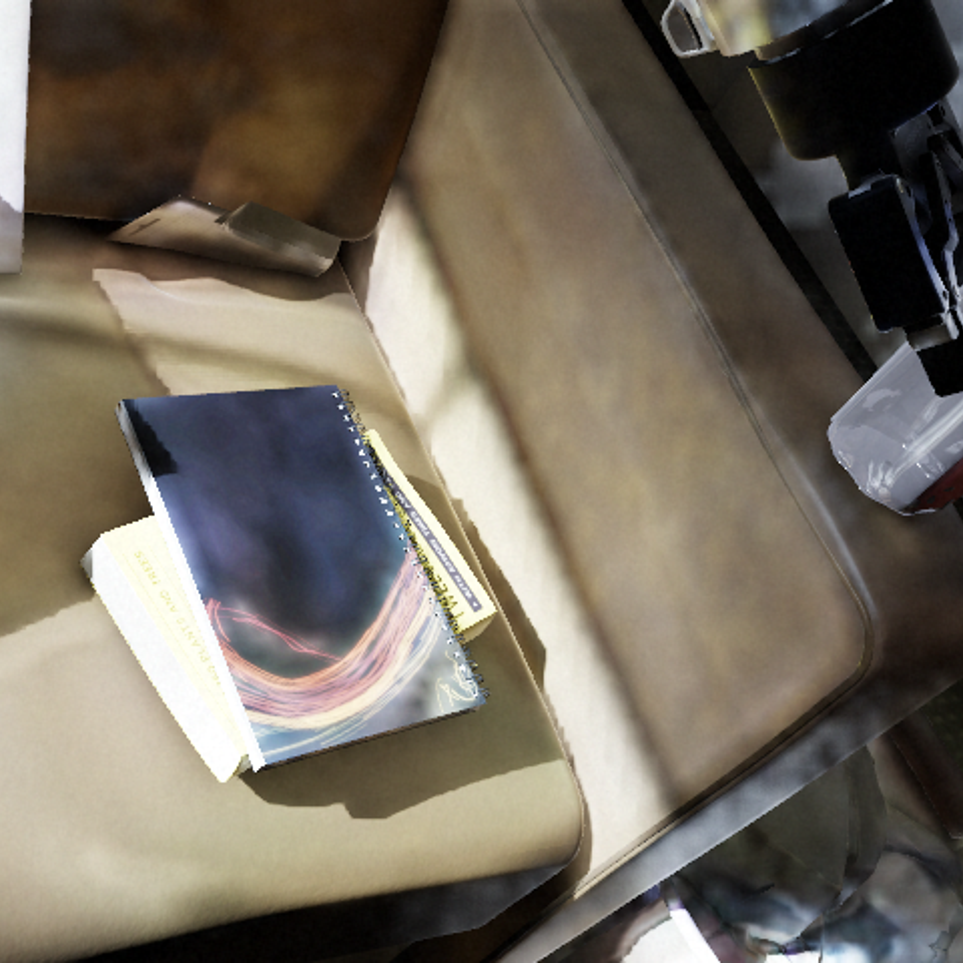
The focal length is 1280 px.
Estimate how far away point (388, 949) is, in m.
0.944
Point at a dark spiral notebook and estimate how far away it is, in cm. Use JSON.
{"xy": [295, 506], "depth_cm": 71.9}
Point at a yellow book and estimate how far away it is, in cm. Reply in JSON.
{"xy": [125, 554], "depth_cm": 65.9}
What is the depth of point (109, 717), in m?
0.652
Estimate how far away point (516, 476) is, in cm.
85.0
